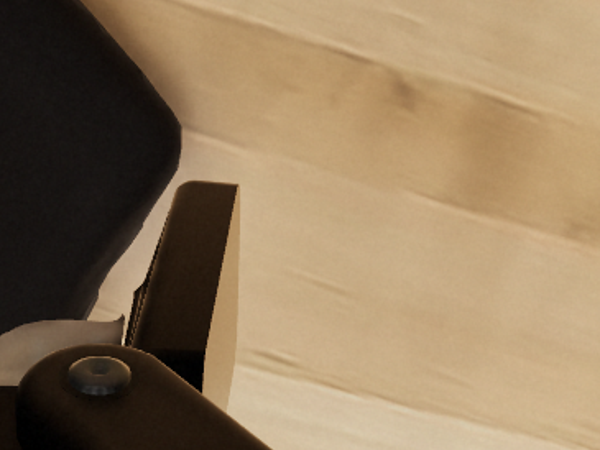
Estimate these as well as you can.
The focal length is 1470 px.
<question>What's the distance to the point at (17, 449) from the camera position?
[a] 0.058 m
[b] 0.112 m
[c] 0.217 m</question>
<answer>[b]</answer>
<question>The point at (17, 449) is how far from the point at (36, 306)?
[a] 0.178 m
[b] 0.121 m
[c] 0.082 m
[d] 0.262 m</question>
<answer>[a]</answer>
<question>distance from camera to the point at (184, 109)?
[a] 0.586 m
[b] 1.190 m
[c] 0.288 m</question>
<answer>[c]</answer>
